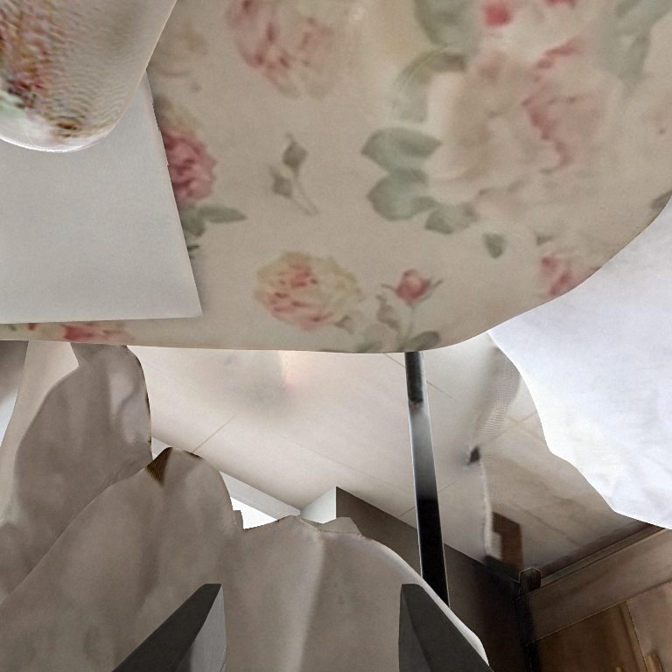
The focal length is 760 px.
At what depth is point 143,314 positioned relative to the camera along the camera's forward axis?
0.429 metres

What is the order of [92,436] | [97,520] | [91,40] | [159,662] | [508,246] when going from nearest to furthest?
1. [159,662]
2. [91,40]
3. [508,246]
4. [97,520]
5. [92,436]

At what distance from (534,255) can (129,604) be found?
0.291 metres

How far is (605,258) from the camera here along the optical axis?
40.3 cm

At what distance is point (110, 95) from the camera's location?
27.6cm

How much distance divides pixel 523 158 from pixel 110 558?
1.050ft

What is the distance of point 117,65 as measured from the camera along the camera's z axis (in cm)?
26.5

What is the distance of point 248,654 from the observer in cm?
37.7

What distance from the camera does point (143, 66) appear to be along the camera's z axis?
0.932 ft

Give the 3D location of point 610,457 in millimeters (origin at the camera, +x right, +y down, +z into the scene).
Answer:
(323, 143, 889)

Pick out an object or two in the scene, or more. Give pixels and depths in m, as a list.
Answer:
- long black bar (429, 554): 0.542 m

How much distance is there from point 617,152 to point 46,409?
46.9cm

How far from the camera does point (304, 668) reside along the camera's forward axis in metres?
0.373

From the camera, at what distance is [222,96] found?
1.126 feet

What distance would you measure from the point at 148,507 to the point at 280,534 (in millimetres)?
101

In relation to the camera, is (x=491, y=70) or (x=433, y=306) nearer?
(x=491, y=70)

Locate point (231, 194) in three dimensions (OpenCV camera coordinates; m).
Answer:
(-0.052, -0.071, 0.379)

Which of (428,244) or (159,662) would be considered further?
(428,244)
